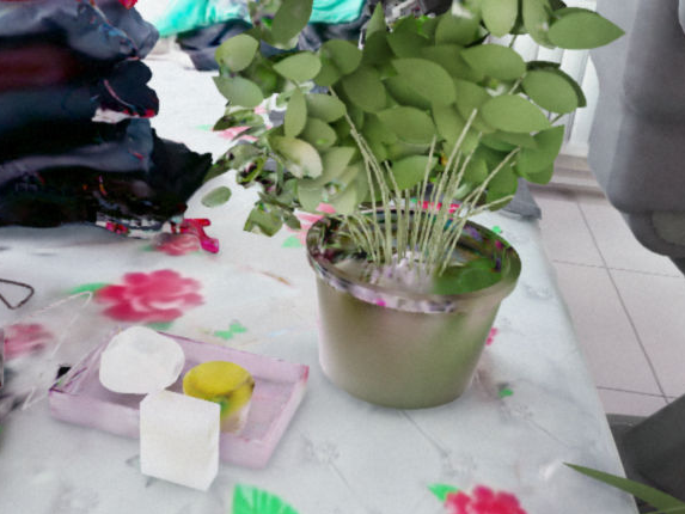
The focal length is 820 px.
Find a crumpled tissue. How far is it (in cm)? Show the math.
Position in the image: (150, 367)
Edge pixels: (100, 359), (184, 359)
Size in pixels = 184 - 100 = 84 px
Actual size ≈ 7.8 cm
Distance = focal length * actual size / size in pixels = 820 * 7.8 / 84 = 76.1 cm
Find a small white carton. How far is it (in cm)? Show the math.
Position in the image: (167, 441)
Edge pixels: (140, 429), (218, 448)
Size in pixels = sqrt((218 - 140)^2 + (448 - 429)^2) = 80 px
Actual size ≈ 6.6 cm
Distance = focal length * actual size / size in pixels = 820 * 6.6 / 80 = 67.7 cm
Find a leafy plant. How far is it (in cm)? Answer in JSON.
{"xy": [393, 320], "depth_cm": 73.7}
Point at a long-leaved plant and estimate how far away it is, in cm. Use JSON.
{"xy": [659, 497], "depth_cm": 69.7}
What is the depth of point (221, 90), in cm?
64.5
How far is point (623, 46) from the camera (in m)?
1.073
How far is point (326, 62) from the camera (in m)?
0.651
